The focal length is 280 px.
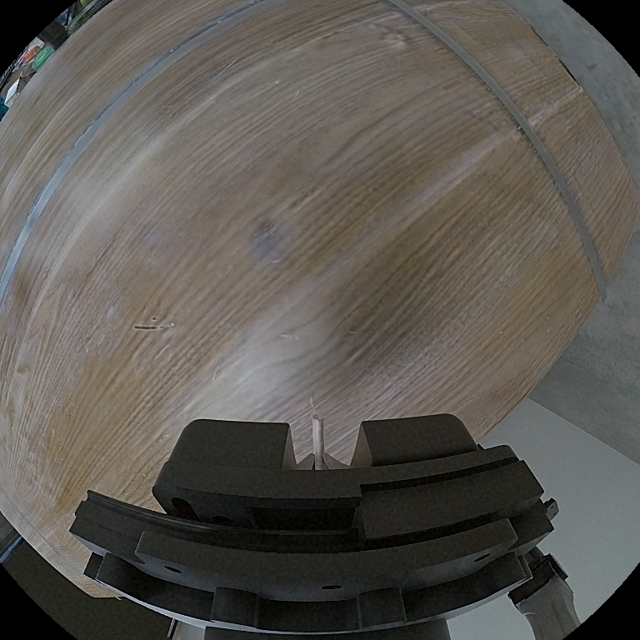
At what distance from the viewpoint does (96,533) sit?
0.024 metres

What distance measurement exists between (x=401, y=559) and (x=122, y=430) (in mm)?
272

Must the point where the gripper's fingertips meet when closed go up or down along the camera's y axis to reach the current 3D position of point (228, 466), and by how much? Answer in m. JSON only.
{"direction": "up", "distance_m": 0.057}

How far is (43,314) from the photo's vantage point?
17.5 cm

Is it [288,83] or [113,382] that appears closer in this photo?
[288,83]

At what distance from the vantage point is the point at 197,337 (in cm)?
18.8

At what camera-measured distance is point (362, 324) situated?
19.3cm

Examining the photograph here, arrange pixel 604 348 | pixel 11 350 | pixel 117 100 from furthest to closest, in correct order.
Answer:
1. pixel 604 348
2. pixel 11 350
3. pixel 117 100

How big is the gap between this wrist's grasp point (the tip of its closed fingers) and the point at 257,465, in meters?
0.122

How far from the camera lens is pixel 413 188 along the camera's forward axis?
0.179 m

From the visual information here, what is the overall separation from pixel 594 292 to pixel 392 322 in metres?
0.262

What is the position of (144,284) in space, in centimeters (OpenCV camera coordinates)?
(-13.3, -2.7, 17.9)

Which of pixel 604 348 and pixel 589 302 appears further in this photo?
pixel 604 348

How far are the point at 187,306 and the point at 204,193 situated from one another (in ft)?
0.270

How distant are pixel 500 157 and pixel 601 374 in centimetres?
77.4

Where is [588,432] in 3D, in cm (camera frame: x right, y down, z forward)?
(104.4, 43.9, 64.4)

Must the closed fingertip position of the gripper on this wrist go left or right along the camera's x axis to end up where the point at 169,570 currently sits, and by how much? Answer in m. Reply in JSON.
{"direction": "left", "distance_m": 0.018}

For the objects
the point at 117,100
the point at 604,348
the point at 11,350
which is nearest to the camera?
the point at 117,100

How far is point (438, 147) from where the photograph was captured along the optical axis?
174 mm

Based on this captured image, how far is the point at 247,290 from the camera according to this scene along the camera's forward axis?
7.28 inches

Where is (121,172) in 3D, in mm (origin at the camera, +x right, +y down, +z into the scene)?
(-163, -121, 163)

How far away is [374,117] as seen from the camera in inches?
6.63

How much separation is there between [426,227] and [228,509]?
0.659 ft

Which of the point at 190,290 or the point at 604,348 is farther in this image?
the point at 604,348

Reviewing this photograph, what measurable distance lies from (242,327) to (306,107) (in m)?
0.172

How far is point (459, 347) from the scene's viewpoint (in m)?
0.200

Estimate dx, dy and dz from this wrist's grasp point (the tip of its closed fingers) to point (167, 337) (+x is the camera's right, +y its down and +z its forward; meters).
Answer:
(-0.113, -0.066, 0.042)
